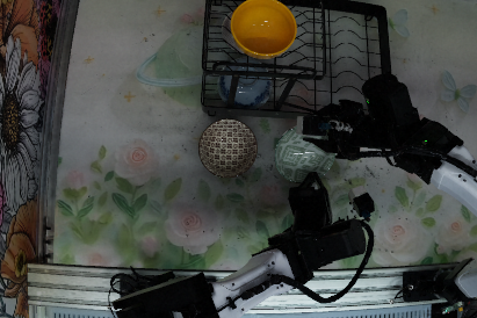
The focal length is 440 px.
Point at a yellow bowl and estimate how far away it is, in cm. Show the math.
Position in the image: (251, 27)
Edge pixels: (230, 28), (297, 28)
Size in the image = 297 − 230 = 67 px
Real size ≈ 11.2 cm
Depth = focal length × real size / size in the image = 440 × 11.2 / 67 = 73.6 cm
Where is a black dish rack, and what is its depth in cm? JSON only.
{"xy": [367, 8], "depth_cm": 97.5}
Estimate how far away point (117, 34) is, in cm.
93.9
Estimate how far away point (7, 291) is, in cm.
72.4
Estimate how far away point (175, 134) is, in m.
0.92
